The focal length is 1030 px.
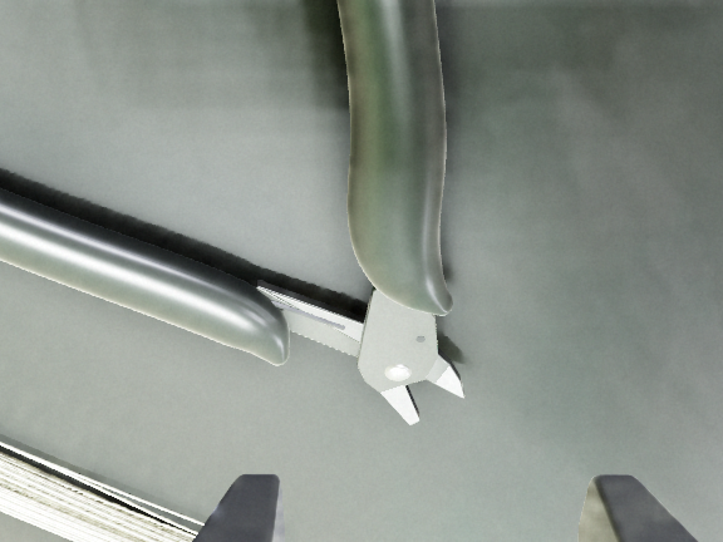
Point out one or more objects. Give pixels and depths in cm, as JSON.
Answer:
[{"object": "wire cutters", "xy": [370, 29], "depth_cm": 12.5}]

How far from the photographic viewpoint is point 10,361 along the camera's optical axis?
0.602ft

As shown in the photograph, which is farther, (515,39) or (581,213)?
(581,213)

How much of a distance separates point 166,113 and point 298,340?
0.05 m

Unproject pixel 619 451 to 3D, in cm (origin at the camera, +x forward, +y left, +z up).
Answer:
(21.0, -5.3, -3.7)

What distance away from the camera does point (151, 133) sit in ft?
0.48

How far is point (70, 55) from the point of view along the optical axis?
5.38 inches

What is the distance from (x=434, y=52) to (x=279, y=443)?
101 millimetres

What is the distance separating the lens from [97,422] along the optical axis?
19.8 centimetres

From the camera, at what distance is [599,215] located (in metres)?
0.16

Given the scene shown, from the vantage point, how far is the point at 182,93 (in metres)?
0.14

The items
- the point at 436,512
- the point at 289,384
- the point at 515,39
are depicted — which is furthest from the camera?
the point at 436,512

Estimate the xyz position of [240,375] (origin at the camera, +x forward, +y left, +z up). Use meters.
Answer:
(0.188, 0.022, -0.019)

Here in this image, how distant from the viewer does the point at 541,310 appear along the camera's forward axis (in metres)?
0.18

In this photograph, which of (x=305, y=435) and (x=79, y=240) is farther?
(x=305, y=435)

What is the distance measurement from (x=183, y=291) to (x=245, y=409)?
1.75 inches

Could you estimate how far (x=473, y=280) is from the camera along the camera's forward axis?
0.17 metres
